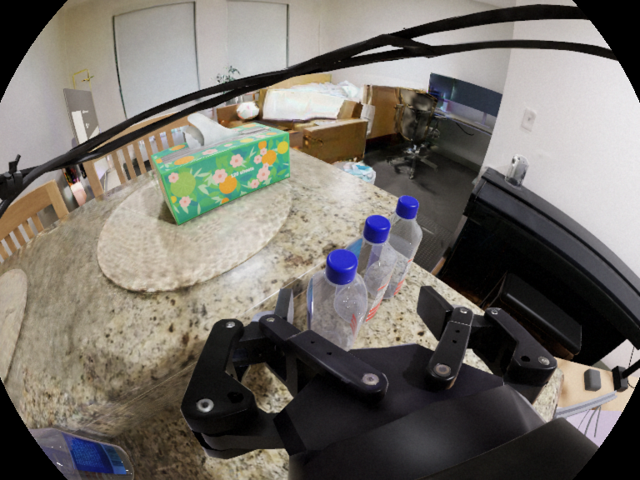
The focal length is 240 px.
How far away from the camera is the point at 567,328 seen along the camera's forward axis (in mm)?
654

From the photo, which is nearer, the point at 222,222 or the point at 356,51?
the point at 356,51

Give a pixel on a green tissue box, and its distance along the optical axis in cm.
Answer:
(246, 171), 37.3 cm

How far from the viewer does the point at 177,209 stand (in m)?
0.317

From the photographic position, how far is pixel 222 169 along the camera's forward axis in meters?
0.339

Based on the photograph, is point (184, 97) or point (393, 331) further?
point (393, 331)

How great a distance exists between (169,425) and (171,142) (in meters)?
0.889

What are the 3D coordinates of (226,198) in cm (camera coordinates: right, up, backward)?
(-15.5, 6.8, -37.3)

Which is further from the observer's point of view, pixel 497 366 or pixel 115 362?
pixel 115 362

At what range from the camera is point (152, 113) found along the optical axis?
0.089 m

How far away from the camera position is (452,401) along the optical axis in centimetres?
3.5

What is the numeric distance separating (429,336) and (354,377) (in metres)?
0.340

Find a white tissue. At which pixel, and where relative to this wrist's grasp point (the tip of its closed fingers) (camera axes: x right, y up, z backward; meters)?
(205,137), offset (-0.213, 0.208, -0.170)

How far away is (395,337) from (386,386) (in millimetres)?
314

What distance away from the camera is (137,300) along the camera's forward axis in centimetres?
23.2

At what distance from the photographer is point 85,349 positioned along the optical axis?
16.7 cm

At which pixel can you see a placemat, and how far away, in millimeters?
[204, 242], 306 millimeters

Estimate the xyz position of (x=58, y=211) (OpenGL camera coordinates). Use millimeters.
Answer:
(-715, 79, -371)

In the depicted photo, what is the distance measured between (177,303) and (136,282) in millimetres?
77

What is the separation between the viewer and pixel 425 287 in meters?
0.148
